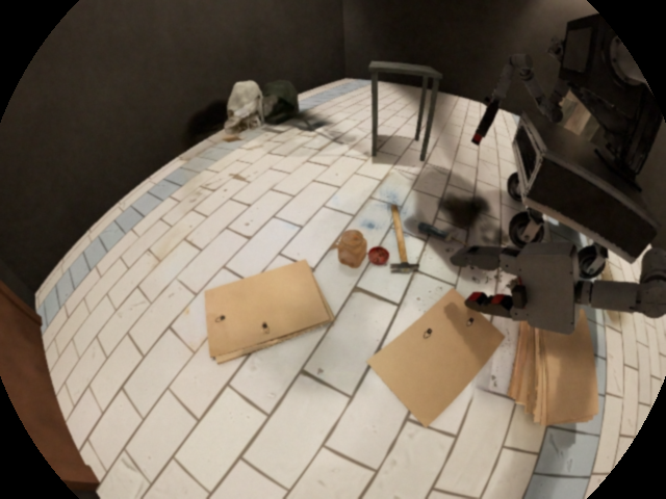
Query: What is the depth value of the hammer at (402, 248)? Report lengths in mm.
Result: 723mm
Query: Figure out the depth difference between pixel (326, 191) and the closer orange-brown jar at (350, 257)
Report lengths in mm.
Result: 294mm
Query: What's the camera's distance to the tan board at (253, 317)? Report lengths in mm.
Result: 602mm
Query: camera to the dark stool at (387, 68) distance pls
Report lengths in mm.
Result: 797mm
